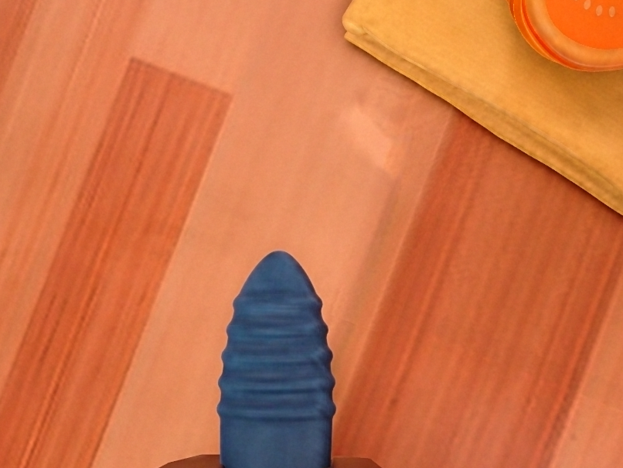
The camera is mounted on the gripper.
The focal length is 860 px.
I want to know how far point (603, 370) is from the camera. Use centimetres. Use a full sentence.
The distance from the camera to point (603, 370) is 23.7 cm.
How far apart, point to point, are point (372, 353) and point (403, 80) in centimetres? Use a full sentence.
The vector from point (372, 353) to point (403, 80) has a length of 7.6 cm.
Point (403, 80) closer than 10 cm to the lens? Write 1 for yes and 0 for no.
0
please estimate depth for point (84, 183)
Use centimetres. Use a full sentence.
The picture puts point (84, 183) at a depth of 23.9 cm.
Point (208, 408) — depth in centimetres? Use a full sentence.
The distance from the camera to point (208, 408) is 23.7 cm.
